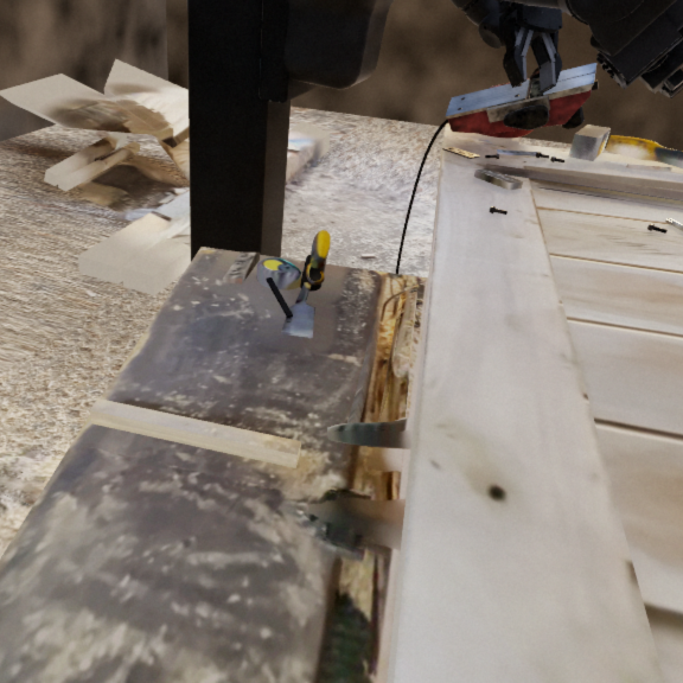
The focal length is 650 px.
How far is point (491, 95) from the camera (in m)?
1.287
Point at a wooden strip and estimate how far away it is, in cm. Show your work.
Position in the image: (128, 414)
Endpoints: (90, 409), (299, 455)
Span in the image = √((299 - 90)² + (455 - 409)²) = 214 px
Real span ≈ 26.3 cm
Distance = focal length × real span / span in the image = 650 × 26.3 / 214 = 79.9 cm
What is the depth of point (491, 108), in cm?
126.0
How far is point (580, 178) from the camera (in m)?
1.108
